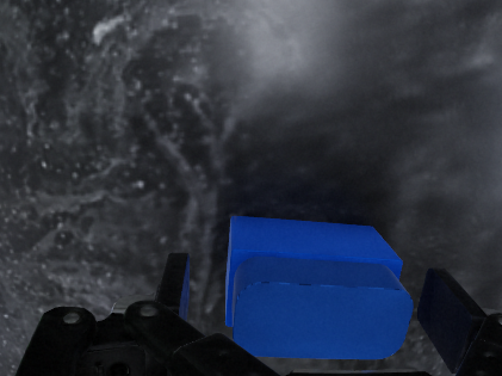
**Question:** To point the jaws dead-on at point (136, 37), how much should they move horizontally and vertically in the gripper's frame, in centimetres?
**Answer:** 7 cm to the left; 9 cm up.

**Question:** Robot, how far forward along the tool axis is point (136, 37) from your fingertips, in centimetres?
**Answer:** Around 3 cm.

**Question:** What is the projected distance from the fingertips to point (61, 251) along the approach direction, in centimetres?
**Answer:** Around 3 cm.

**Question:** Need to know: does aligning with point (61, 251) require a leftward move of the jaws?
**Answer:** Yep.

